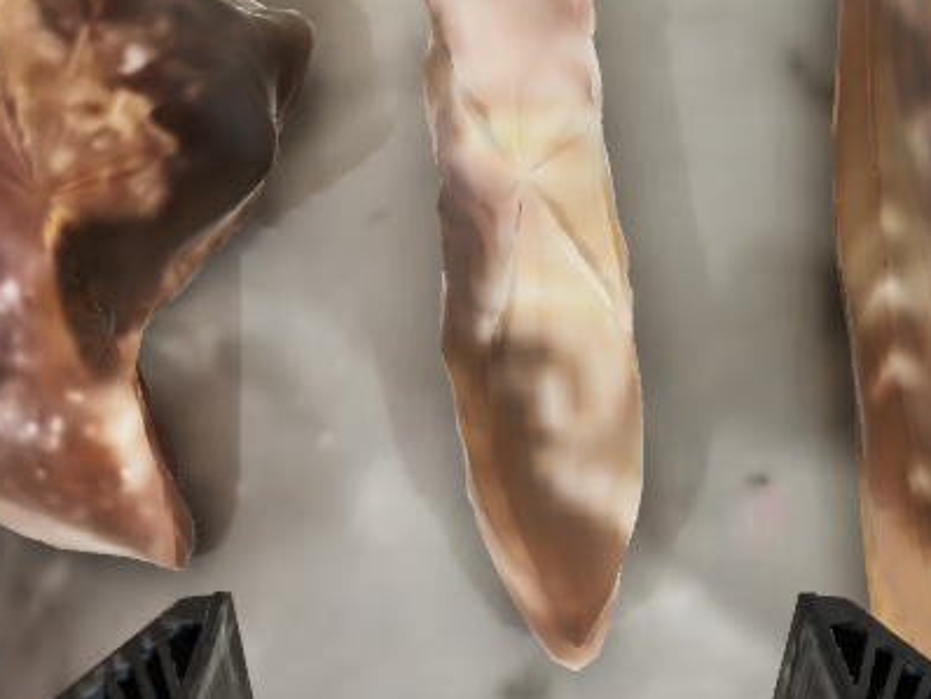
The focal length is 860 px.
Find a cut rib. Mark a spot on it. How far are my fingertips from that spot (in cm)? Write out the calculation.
Where the fingertips would meet: pixel (561, 624), depth ≈ 10.1 cm
Cut rib: pixel (534, 129), depth ≈ 18.7 cm
Ahead = object depth - fingertip depth = 18.7 - 10.1 = 8.6 cm
Right of the fingertips ≈ 0.1 cm
Down from the fingertips ≈ -8.0 cm
Distance = sqrt(ahead^2 + right^2 + down^2) = sqrt(8.6^2 + 0.1^2 + (-8.0)^2) = 11.7 cm
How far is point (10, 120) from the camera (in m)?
0.178
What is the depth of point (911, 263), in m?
0.182
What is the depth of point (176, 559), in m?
0.180
